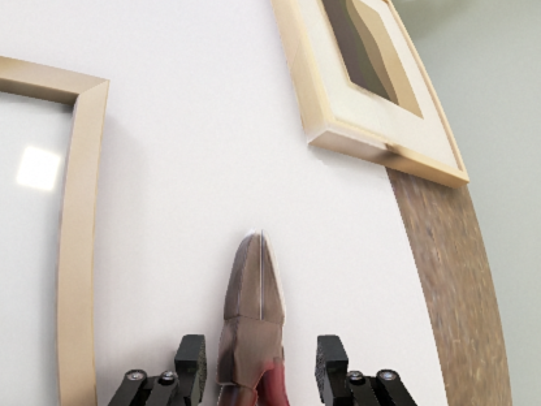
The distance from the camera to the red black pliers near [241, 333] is 139 mm.
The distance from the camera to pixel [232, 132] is 195 mm.
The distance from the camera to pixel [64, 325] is 97 mm.
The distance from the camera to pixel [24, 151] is 114 mm.
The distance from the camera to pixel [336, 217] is 221 mm.
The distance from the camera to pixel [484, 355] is 289 mm.
